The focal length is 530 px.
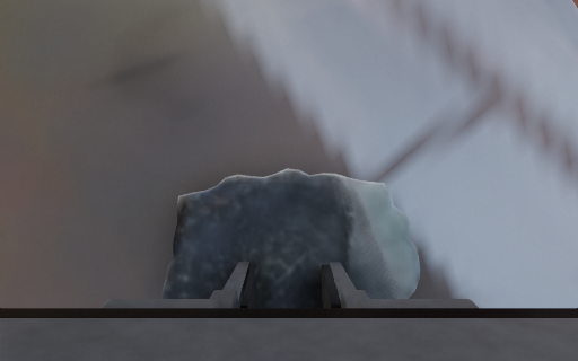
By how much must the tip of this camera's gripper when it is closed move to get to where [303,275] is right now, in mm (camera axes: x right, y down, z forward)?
(5, -2, -1)

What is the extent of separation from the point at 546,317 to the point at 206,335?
0.064 metres

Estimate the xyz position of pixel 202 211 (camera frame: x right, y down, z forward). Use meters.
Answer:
(-0.034, 0.012, 0.211)

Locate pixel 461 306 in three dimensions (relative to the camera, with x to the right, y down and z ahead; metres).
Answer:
(0.037, 0.027, 0.115)

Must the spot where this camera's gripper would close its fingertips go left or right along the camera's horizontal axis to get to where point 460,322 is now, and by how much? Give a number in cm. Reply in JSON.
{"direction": "right", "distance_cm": 3.1}

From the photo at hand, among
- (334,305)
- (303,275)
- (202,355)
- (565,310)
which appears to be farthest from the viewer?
(303,275)

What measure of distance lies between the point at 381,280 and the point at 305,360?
0.400ft

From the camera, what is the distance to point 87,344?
0.088m

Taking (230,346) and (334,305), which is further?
(334,305)

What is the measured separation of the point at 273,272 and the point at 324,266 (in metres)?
0.019

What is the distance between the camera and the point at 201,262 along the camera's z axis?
0.203m

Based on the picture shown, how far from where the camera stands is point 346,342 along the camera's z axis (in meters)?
0.088

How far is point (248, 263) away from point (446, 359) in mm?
121

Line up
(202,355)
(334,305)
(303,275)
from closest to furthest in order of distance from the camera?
(202,355)
(334,305)
(303,275)

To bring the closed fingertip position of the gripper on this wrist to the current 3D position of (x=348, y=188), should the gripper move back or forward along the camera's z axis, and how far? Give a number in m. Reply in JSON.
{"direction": "forward", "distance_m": 0.020}

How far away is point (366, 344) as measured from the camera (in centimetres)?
8.8

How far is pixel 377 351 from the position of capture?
85 mm

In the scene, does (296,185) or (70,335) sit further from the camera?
(296,185)

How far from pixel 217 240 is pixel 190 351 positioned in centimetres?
12.1

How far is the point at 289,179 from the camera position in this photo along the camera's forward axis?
0.215 m

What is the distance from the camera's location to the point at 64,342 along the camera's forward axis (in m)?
0.088

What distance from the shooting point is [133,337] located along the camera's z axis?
0.296 ft

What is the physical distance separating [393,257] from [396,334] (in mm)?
115

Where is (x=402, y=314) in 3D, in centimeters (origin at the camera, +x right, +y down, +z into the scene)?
(2.2, 2.6, 10.2)

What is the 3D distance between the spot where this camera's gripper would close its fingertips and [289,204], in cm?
3.0

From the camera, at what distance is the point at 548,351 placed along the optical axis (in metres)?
0.085
